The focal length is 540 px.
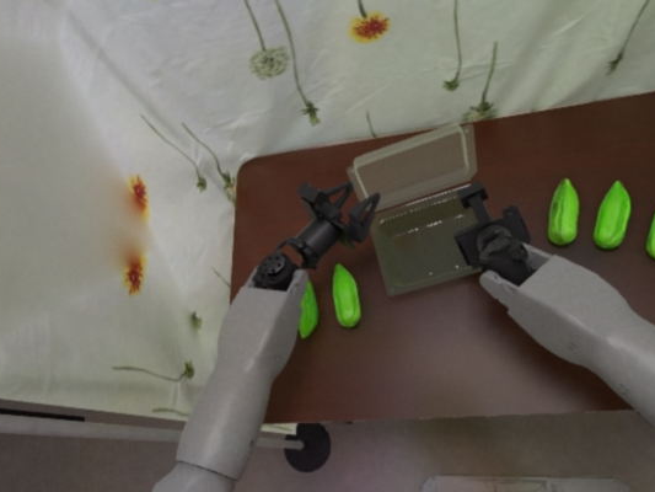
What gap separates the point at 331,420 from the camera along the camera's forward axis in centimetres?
101.4

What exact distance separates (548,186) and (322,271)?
0.482m

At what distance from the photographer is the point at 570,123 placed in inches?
42.78

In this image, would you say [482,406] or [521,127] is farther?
[521,127]

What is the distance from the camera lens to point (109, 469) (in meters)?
1.911

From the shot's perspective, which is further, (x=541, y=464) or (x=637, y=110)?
(x=541, y=464)

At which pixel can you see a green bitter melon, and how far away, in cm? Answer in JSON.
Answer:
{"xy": [604, 234], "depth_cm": 94.9}

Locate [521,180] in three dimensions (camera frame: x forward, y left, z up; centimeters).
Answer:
(107.4, -38.8, 13.1)

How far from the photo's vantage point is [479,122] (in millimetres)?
1147

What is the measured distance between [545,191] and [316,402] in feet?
1.985

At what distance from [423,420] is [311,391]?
75.0 cm

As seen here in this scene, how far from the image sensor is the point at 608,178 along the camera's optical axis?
3.362 feet

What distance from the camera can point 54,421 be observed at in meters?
0.748

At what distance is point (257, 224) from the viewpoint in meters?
1.216

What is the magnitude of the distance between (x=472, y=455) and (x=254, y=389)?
1.057 m

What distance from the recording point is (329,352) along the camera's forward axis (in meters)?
1.062

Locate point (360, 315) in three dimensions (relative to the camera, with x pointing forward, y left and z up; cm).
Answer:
(107.0, -6.6, -13.8)

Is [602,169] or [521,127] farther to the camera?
[521,127]
